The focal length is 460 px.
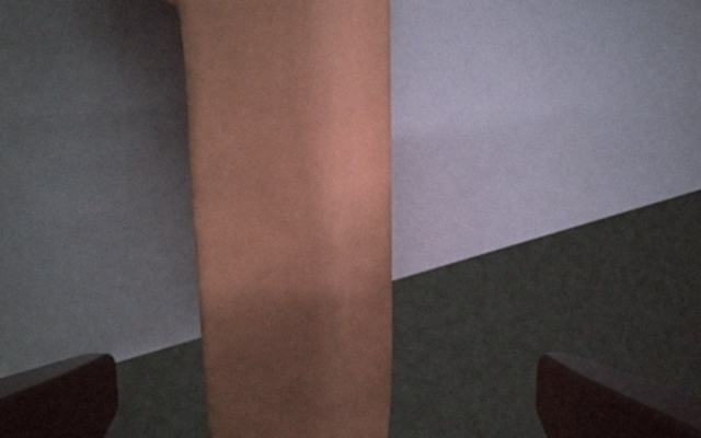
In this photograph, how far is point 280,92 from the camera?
0.06 metres

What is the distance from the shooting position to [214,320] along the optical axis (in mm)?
62

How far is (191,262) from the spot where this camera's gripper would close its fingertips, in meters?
0.08

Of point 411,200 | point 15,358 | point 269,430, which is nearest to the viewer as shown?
point 269,430

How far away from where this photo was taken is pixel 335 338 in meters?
0.06

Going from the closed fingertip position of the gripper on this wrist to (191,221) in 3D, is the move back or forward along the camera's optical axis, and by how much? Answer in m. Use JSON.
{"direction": "forward", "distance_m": 0.064}

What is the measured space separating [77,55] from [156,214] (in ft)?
0.17

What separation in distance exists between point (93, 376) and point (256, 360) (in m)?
0.03

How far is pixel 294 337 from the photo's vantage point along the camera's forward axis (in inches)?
2.28

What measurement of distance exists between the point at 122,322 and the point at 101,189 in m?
0.04

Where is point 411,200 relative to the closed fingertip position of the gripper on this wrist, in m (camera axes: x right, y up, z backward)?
(0.025, 0.034, -0.083)

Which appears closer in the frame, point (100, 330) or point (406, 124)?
point (100, 330)

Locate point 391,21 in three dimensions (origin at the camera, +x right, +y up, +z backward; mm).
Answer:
(15, 70, -163)

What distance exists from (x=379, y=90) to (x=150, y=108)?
0.345 ft

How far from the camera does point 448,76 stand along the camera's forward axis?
167mm

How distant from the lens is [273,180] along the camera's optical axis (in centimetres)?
5.8

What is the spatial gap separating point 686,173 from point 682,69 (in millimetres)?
45

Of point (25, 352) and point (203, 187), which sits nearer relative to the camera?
point (203, 187)

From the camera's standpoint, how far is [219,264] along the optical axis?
61 mm

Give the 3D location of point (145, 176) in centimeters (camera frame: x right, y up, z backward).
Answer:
(-6.2, 1.3, -13.8)

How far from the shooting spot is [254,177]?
59 mm

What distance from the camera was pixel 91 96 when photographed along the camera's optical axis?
13.6 cm

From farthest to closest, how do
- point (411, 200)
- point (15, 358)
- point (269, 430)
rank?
1. point (411, 200)
2. point (15, 358)
3. point (269, 430)

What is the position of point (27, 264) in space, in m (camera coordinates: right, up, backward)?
(-0.090, -0.013, -0.129)

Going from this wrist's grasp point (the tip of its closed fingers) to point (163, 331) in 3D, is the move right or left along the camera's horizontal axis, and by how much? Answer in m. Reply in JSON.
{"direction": "left", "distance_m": 0.051}

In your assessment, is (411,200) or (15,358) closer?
(15,358)

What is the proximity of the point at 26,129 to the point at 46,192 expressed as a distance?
0.74 inches
